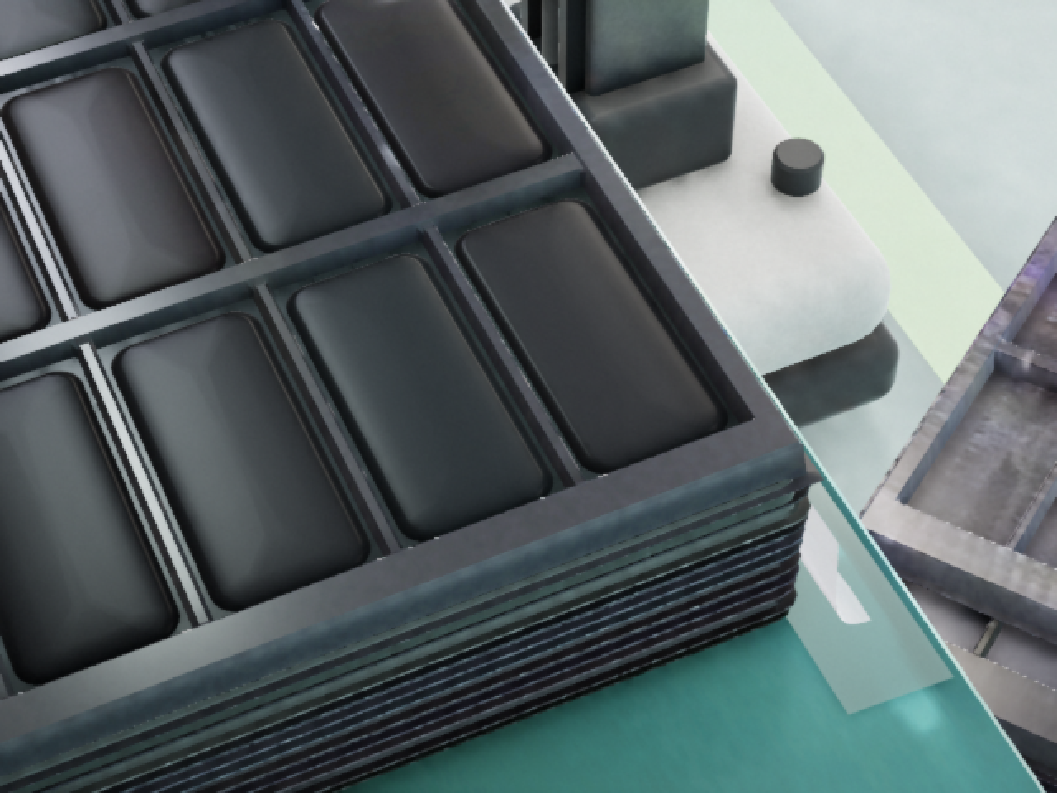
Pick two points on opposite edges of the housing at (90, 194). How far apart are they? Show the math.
Physical size ≈ 5.2 cm
Edge pixels: (43, 215), (176, 157)
Size in pixels = √((176 - 43)² + (215 - 157)²) = 145 px
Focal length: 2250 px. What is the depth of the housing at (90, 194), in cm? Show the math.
Distance from the camera = focal length · physical size / size in pixels = 2250 · 5.2 / 145 = 80.7 cm
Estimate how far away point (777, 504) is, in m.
0.727
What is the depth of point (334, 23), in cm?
85.8
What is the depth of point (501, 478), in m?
0.715
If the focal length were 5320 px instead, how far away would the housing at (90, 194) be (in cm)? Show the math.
Distance from the camera = focal length · physical size / size in pixels = 5320 · 5.2 / 145 = 190.8 cm
